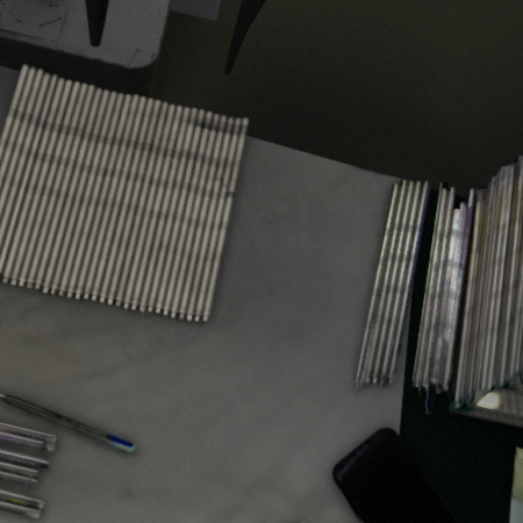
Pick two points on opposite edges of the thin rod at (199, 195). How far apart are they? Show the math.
True size ≈ 22.7 cm
Endpoints: (172, 318), (217, 114)
Size in the image = √((217 − 172)² + (318 − 114)²) = 209 px
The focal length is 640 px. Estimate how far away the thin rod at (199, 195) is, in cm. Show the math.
Depth = focal length × true size / size in the image = 640 × 22.7 / 209 = 69.5 cm
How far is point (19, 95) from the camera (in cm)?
67.0
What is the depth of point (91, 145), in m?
0.67
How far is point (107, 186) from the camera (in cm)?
65.8
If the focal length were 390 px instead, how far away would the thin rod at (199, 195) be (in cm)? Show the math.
Depth = focal length × true size / size in the image = 390 × 22.7 / 209 = 42.4 cm
